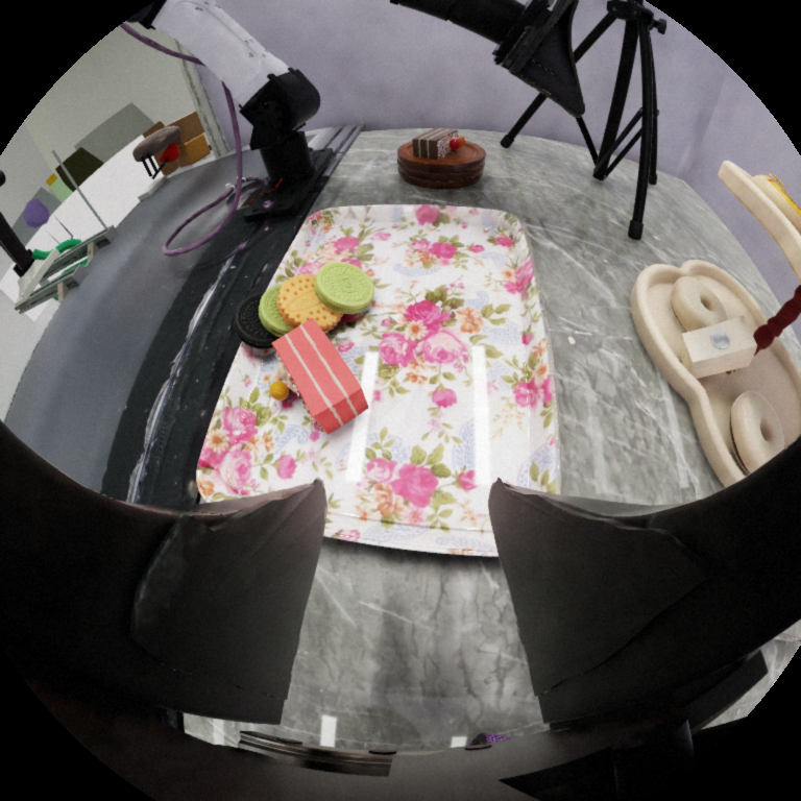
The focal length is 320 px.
Figure out the distance from the fingertips to the green cookie at [339, 295]. Report lengths in centimeters. A rough figure will do.
Answer: The green cookie at [339, 295] sits 16 cm from the gripper's fingertips.
What's the sideways correction so the jaws line up with the brown round disc at [477, 153] (centimeters)? A rough figure will do.
Answer: The lateral move that lines the hand up with the brown round disc at [477, 153] is 9 cm to the right.
Which sits nearest the claw tips: the black cookie at [244, 325] or the point at [437, 551]?
Answer: Measured against the black cookie at [244, 325] and the point at [437, 551], the gripper tips sit closer to the point at [437, 551].
Does the white cake slice at [712, 358] lie on the left-hand or right-hand side of the gripper?
Answer: Aligning the TCP with the white cake slice at [712, 358] requires a shift to the right.
What's the sideways correction so the jaws line up with the red striped cake slice at [322, 375] (centimeters)? A rough figure will do.
Answer: The lateral move that lines the hand up with the red striped cake slice at [322, 375] is 5 cm to the left.
From the wrist camera view, is the point at [131, 451] on the gripper's left side?
Answer: yes
How far ahead, along the approach direction, is the red striped cake slice at [322, 375] from the gripper fingers (centimeters)? A rough figure will do.
Answer: The gripper's remaining advance to be level with the red striped cake slice at [322, 375] is 9 cm.
Range to the white cake slice at [712, 358] (centimeters)? A rough figure will do.
Answer: From the look of it, the white cake slice at [712, 358] is 16 cm from the camera.
